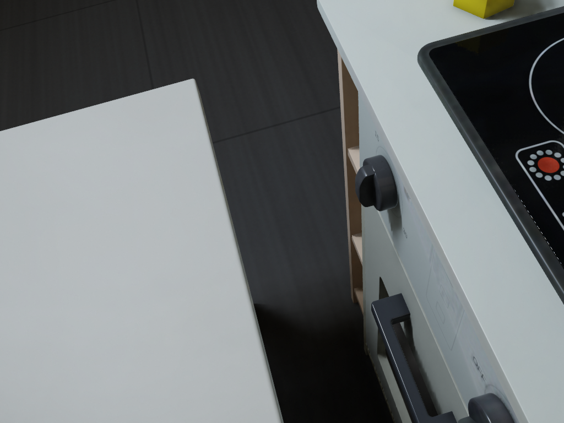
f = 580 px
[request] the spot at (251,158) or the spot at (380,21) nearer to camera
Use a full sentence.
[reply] Of the spot at (251,158) and the spot at (380,21), the one in front from the camera's view is the spot at (380,21).
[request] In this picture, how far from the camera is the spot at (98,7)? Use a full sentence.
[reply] The estimated depth of the spot at (98,7) from the camera is 1415 mm.
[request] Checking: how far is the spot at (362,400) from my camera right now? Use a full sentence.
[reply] By my estimate, the spot at (362,400) is 806 mm from the camera.
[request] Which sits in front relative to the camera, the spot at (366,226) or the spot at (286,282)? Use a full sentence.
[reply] In the depth comparison of the spot at (366,226) and the spot at (286,282), the closer one is the spot at (366,226).
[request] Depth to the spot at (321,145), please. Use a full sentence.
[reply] Relative to the camera, the spot at (321,145) sits at a depth of 1078 mm.
